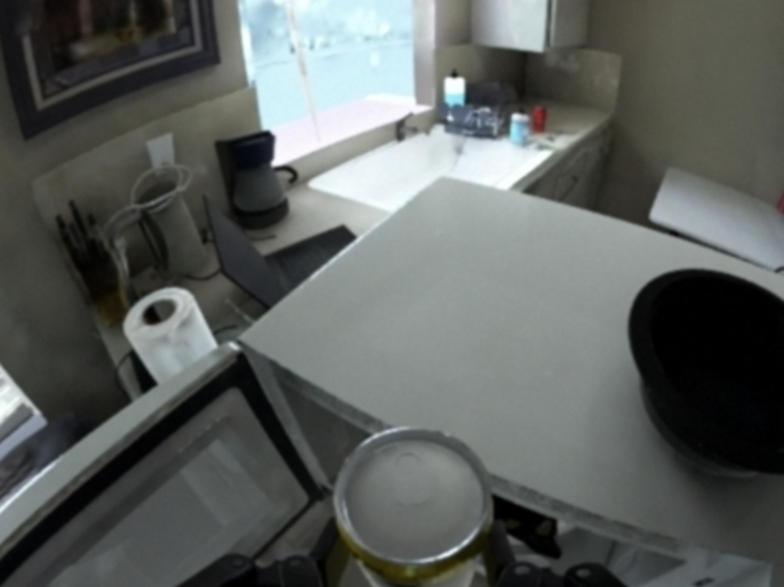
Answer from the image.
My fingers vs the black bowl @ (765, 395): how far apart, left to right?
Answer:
right 10.5 inches
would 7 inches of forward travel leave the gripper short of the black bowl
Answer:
no
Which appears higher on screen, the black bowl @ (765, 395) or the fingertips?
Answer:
the black bowl @ (765, 395)
